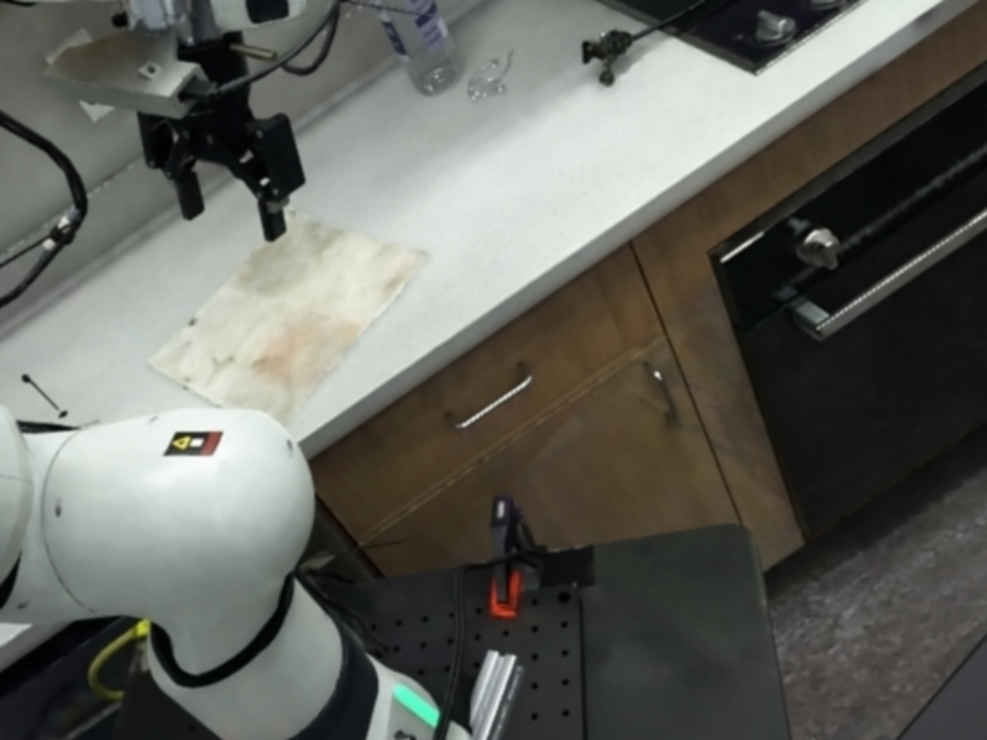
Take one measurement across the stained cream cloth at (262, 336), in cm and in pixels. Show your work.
True span ≈ 28.7 cm
Opposite edges: (209, 399), (354, 232)
Apparent span = √((354 − 209)² + (399 − 232)²) = 221 px
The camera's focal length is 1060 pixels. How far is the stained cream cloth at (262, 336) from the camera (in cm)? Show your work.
Depth = focal length × true span / apparent span = 1060 × 28.7 / 221 = 137.7 cm
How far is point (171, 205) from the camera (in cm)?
162.5
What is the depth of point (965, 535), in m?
1.65
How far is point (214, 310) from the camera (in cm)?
139.4
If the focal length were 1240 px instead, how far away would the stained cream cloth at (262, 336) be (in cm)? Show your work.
Depth = focal length × true span / apparent span = 1240 × 28.7 / 221 = 161.0 cm
